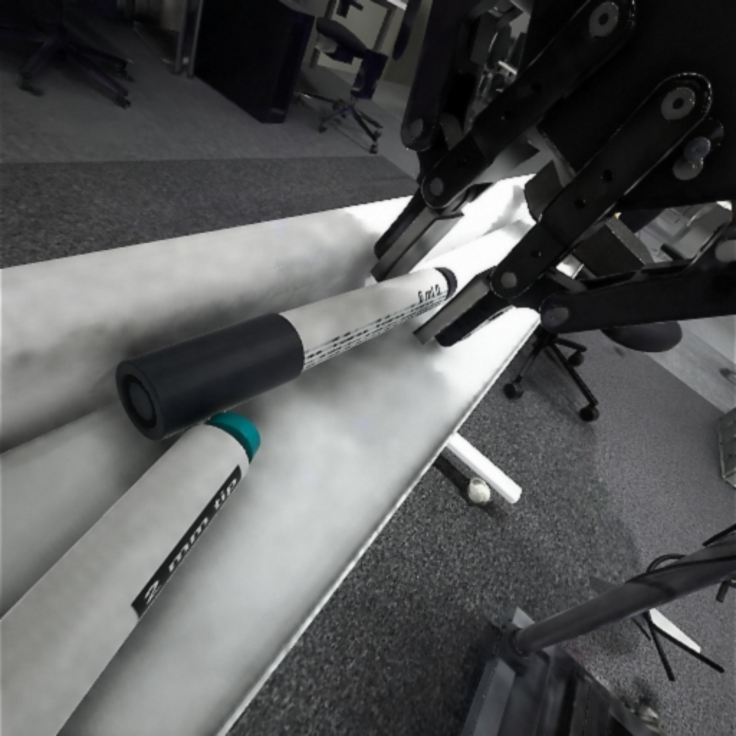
- How far apart, point to point, are the black capped marker at (390, 309) and the black office chair at (539, 342)?
- ~1744 mm.
- Quick check: how far is pixel (534, 105) from the teal capped marker at (148, 523)?
- ~131 mm.
- Out of pixel (465, 345) and the black office chair at (539, 342), which one is the farther away?
- The black office chair at (539, 342).
- Camera-wise, pixel (397, 722) or the teal capped marker at (148, 523), which is closer?
- The teal capped marker at (148, 523).
- Which is more close to camera, the black capped marker at (390, 309) or pixel (630, 654)?
- The black capped marker at (390, 309).
- how far away is pixel (534, 105) from the camera in this shot
- ~114 mm.
- If you measured from the camera, would pixel (101, 298) or pixel (32, 157) be closer?
- Pixel (101, 298).
